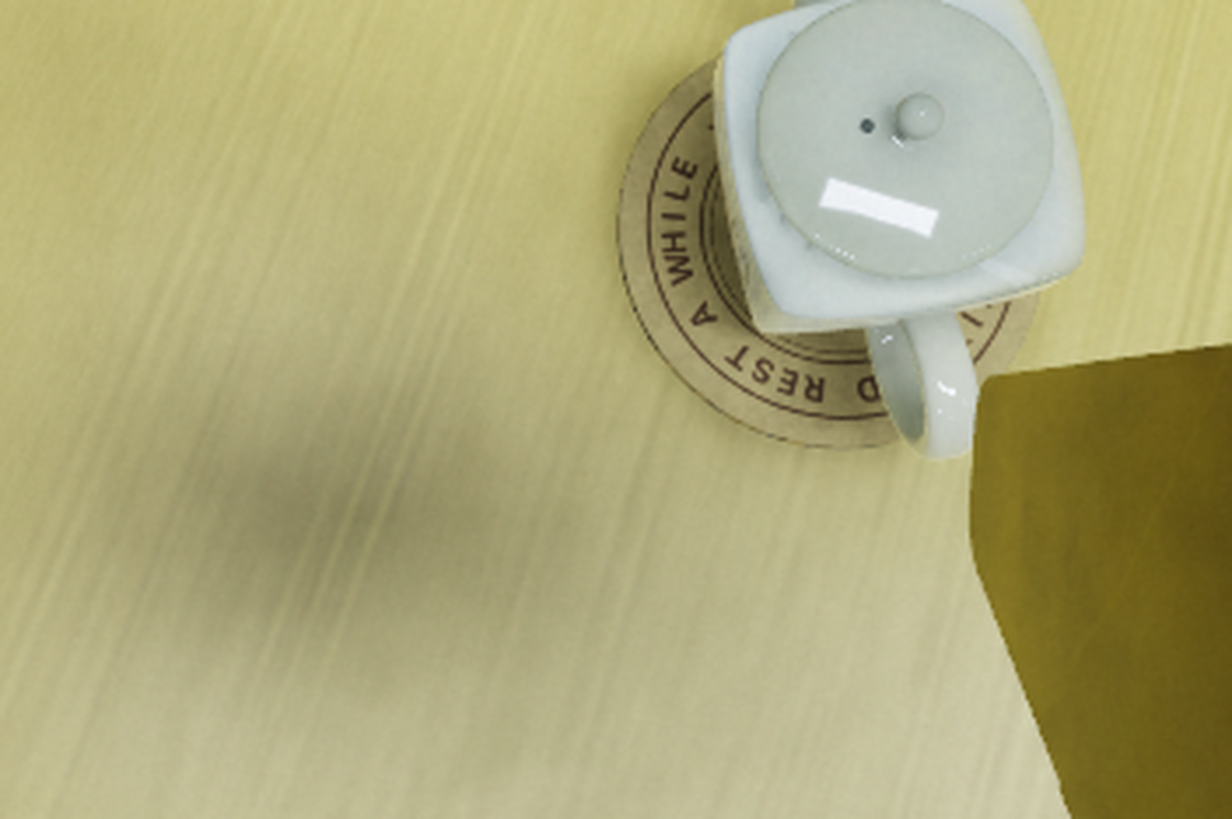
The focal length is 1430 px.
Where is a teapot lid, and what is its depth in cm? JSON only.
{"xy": [883, 117], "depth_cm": 25.0}
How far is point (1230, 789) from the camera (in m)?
0.07
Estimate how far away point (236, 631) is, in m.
0.30
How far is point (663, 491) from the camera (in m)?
0.31
